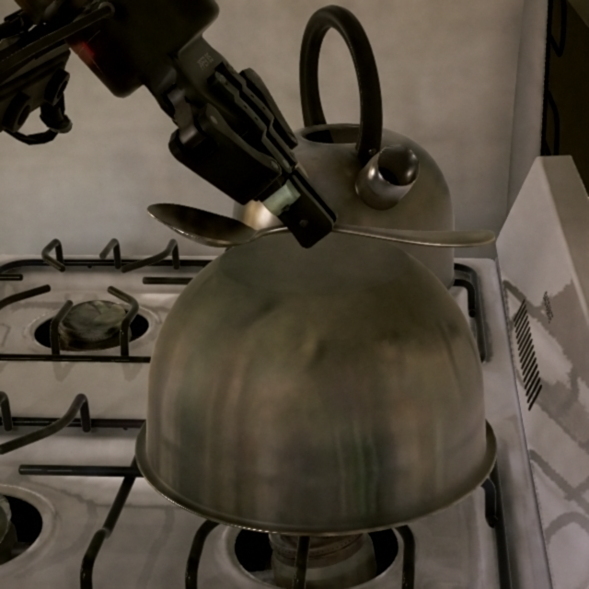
nearest pick (the black burner grate at <142, 263>, the large silver bowl at <294, 417>)	the large silver bowl
camera distance the spot at <117, 456> minus the silver spoon at <225, 234>	16.6 cm
deeper of the spot at <317, 16> and the spot at <548, 121>	the spot at <548, 121>
estimated depth of the spot at <440, 42>	117.4 cm
camera-to-spot at <261, 400> distance	62.0 cm
nearer item, the spot at <515, 79> vs the spot at <10, 82>	the spot at <10, 82>
distance from the spot at <440, 42> to the black burner grate at <142, 263>	36.3 cm
